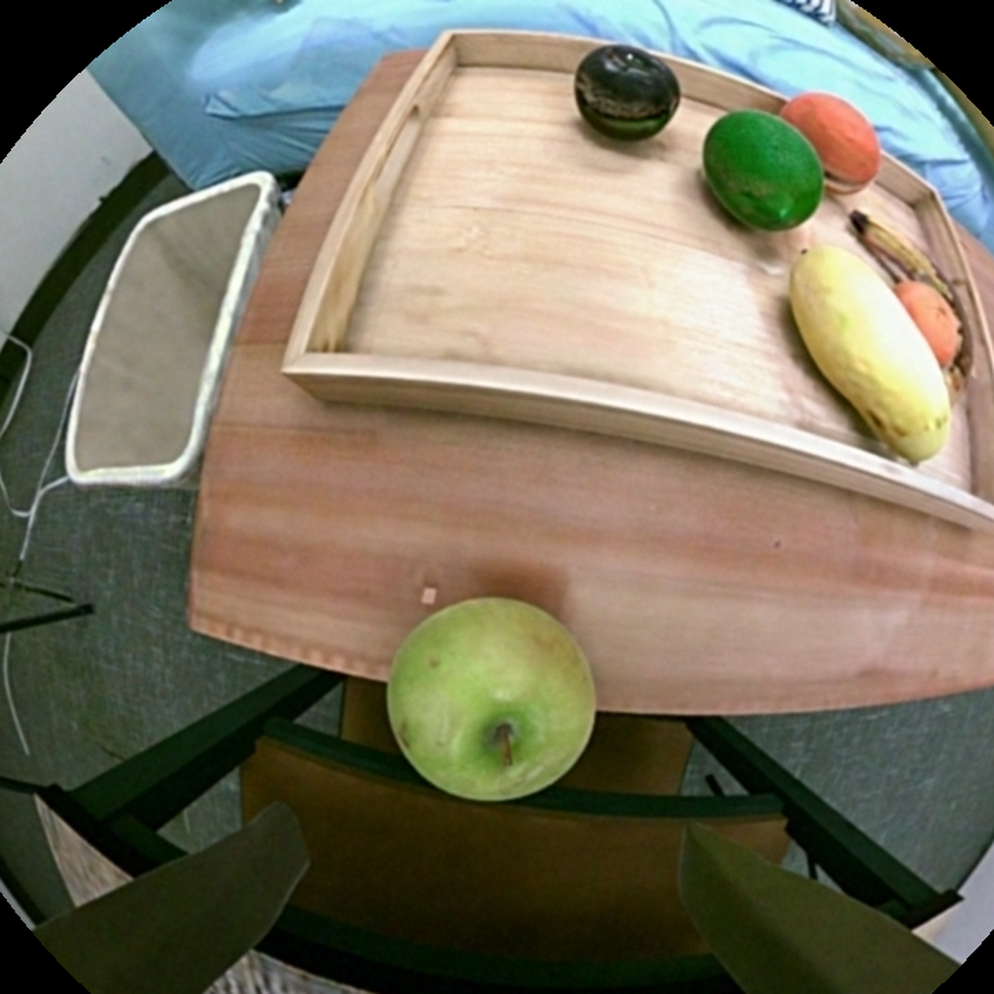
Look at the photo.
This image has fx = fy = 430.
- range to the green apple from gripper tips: 1.5 inches
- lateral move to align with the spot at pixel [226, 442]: Left 5.3 inches
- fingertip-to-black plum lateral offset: Right 2.4 inches
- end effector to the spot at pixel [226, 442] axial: 3.8 inches
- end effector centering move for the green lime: Right 4.5 inches, up 9.6 inches
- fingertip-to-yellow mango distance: 8.9 inches
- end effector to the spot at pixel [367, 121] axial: 3.8 inches
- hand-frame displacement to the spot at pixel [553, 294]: Right 1.0 inches, up 6.8 inches, forward 3.7 inches
